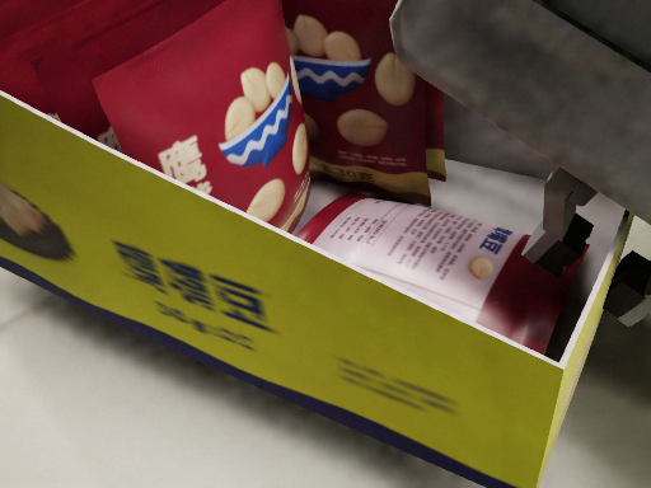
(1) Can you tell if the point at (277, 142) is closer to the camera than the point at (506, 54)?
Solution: No.
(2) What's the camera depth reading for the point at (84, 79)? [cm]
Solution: 20.9 cm or so.
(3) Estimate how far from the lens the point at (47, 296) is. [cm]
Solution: Roughly 34.3 cm.
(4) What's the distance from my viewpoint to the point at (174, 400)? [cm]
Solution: It's about 27.6 cm away.
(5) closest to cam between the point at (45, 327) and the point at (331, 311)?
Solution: The point at (331, 311), it seems.
